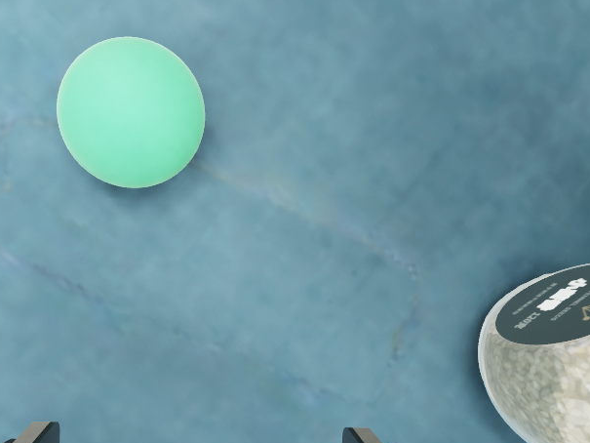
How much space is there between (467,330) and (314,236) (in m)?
0.097

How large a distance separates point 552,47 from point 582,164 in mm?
65

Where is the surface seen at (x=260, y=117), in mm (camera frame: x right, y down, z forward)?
(-19, -54, 237)

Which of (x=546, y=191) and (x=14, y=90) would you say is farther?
(x=546, y=191)

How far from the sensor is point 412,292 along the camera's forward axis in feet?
0.825

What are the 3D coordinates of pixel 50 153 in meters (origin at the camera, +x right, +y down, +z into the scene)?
(-0.124, -0.035, 0.212)

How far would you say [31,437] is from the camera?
0.107 metres

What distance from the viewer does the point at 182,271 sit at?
0.225 meters

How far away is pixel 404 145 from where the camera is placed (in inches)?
9.97

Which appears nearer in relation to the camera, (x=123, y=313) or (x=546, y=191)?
(x=123, y=313)

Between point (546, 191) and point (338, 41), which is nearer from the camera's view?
point (338, 41)

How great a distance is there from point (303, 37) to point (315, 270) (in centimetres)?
12.2

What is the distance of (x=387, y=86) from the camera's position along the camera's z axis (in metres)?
0.252

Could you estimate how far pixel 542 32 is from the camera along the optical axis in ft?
0.895

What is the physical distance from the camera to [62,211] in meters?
0.212

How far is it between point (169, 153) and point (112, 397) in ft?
0.428

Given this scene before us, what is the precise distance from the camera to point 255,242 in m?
0.234
